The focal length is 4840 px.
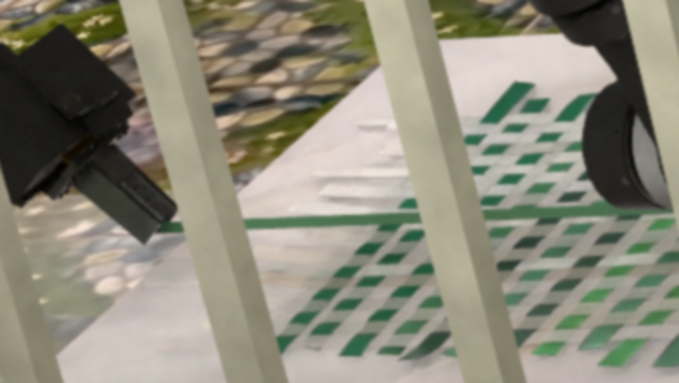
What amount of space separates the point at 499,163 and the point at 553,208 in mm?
196

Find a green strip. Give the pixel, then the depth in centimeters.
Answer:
(415, 219), 321.1 centimeters

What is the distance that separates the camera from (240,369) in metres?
2.148

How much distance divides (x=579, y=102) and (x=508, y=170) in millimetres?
111

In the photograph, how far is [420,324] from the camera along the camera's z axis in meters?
3.129

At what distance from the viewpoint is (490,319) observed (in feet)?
6.817

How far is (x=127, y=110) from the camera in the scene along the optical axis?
10.805ft

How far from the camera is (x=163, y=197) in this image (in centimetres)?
331.4

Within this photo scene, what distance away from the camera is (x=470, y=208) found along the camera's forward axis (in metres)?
2.066

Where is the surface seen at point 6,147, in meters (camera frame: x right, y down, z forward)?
(-0.224, -0.029, 3.254)

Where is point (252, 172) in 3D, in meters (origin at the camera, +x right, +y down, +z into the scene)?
(-0.095, -0.021, 5.291)

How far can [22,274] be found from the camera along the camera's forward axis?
2198mm

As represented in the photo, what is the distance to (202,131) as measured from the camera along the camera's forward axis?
83.04 inches
